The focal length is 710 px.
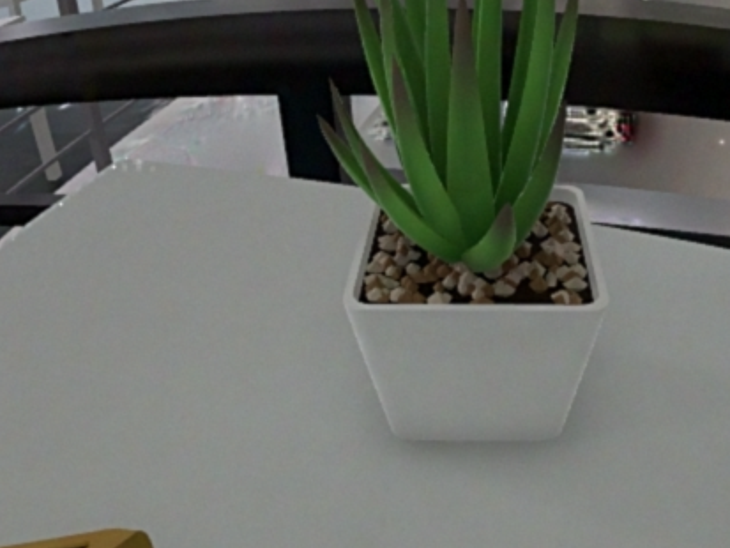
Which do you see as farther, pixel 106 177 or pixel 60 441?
pixel 106 177

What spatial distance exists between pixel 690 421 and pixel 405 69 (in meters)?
0.106

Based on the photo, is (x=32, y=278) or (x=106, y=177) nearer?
(x=32, y=278)

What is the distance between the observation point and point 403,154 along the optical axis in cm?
12.1

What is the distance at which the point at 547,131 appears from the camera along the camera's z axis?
140 mm

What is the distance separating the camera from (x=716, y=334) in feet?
0.588

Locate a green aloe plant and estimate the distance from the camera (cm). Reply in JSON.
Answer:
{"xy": [448, 290], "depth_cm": 14.1}

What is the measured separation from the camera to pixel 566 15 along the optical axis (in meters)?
0.133

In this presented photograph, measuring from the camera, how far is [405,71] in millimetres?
129

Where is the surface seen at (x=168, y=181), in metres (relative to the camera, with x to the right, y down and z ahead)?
(-0.085, -0.040, 0.294)

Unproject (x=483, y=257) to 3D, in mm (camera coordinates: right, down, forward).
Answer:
(22, -3, 129)

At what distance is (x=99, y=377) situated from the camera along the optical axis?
0.629 feet

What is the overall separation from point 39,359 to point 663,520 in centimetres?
17.9

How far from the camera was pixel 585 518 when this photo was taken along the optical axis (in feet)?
0.447

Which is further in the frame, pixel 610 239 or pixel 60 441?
pixel 610 239

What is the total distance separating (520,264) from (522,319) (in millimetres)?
18

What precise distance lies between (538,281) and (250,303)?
10.5 centimetres

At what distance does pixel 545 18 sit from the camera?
0.364ft
